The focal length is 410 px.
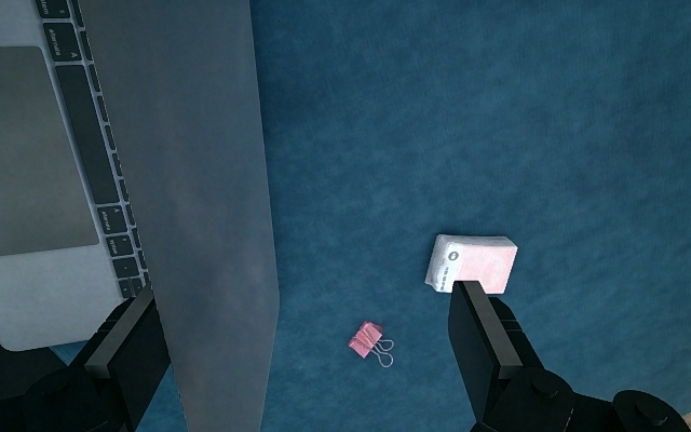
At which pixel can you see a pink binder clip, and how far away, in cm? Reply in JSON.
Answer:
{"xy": [367, 342], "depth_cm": 40.9}

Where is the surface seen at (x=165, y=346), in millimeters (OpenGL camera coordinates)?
(-52, -38, -120)

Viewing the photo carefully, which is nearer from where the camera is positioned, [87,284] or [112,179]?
[112,179]

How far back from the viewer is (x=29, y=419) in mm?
79

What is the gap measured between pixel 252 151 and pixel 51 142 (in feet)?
0.452

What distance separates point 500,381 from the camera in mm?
94

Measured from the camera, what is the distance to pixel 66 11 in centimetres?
24.4

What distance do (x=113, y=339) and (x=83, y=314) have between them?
0.893 feet

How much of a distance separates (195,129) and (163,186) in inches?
1.39

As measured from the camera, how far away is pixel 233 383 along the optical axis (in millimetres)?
185

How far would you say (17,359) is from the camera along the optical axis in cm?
48.5

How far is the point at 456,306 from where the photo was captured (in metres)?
0.125

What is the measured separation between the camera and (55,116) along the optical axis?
0.868ft

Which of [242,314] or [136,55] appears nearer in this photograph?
[136,55]

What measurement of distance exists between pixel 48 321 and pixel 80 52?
0.668 ft

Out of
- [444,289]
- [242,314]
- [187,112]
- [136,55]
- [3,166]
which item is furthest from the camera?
[444,289]

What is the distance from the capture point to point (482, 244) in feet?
1.252

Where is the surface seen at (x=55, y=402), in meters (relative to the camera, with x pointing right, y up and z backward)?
(-0.058, -0.037, -0.083)
